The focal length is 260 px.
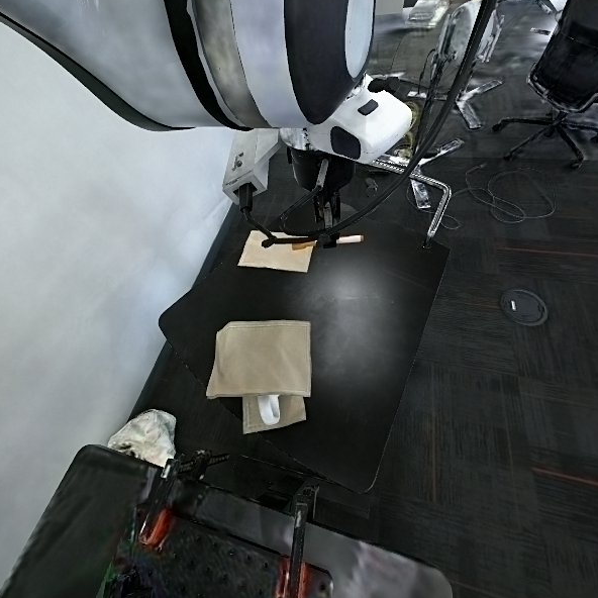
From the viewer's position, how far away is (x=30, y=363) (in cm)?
89.6

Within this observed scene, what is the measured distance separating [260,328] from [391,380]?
239 mm

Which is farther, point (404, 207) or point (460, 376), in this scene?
point (404, 207)

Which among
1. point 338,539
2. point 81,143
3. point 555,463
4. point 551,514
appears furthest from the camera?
point 555,463

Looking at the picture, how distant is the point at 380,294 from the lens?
0.515 m

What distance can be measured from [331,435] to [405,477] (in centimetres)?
104.5

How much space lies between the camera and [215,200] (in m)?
1.812

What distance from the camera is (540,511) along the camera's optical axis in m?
1.055

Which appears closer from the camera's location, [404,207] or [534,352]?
[534,352]

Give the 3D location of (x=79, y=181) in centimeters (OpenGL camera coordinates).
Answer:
(-80.3, 43.1, -95.6)

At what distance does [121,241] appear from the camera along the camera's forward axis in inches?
45.57

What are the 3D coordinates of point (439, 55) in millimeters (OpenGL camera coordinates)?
(828, 1427, -1474)

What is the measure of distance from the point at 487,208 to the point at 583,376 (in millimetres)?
1166

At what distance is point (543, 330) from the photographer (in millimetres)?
1377

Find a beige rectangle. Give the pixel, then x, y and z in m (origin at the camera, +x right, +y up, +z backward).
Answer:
(274,360), at (-0.033, -0.085, -0.360)

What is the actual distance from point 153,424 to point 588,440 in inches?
78.55

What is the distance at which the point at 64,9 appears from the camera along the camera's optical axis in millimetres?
123

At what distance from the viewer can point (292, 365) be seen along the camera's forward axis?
1.173ft

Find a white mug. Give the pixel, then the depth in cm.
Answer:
[273,417], 35.1 cm
